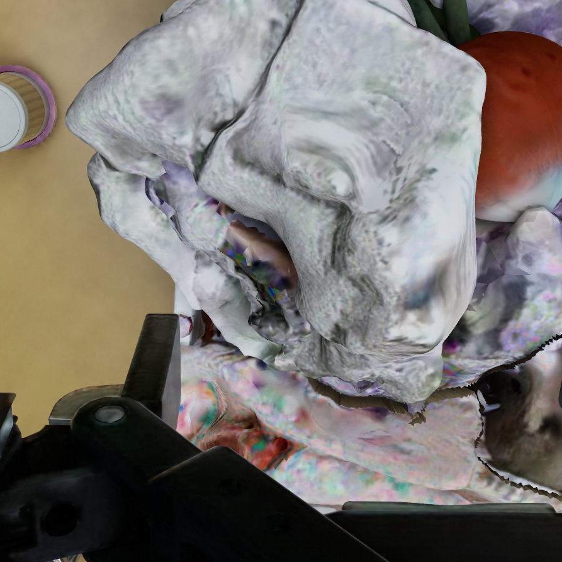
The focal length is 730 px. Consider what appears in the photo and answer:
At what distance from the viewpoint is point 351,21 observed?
26.2 cm

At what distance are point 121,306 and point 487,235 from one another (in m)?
0.270

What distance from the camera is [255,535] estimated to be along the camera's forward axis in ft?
0.274

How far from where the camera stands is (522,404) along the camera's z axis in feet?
1.022

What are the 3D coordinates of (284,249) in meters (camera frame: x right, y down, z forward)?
(0.001, -0.013, 0.294)

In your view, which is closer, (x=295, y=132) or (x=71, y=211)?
(x=295, y=132)

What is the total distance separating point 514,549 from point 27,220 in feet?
1.444

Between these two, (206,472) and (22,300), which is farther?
(22,300)

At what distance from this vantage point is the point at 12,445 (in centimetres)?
10.5

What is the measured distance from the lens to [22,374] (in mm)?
515

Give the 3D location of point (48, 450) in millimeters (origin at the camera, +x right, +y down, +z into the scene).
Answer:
(-36, 26, 113)

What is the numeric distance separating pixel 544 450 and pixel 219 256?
0.512 feet

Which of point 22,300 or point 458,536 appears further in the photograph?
point 22,300

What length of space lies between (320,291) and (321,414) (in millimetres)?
88

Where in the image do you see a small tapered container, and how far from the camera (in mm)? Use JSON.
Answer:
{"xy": [7, 116], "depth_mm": 402}

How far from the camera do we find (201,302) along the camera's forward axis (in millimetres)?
311

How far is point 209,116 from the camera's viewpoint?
0.278 m

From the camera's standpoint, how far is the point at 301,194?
0.860 feet

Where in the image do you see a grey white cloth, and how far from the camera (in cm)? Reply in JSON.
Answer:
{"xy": [287, 92], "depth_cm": 26.7}
